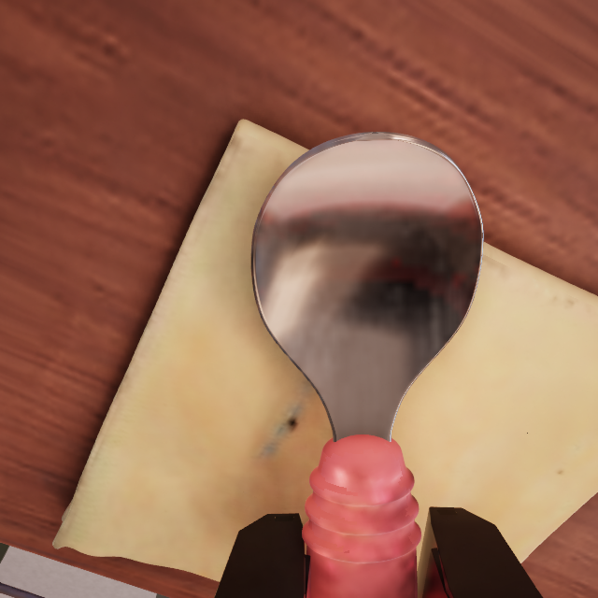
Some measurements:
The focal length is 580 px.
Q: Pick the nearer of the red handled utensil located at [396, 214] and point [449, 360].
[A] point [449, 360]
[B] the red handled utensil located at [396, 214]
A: B
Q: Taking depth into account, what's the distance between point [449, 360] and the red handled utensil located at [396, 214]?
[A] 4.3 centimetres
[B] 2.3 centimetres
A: A
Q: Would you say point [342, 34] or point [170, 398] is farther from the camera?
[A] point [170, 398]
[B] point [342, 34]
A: A
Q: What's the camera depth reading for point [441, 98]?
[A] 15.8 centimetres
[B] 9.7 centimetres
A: B
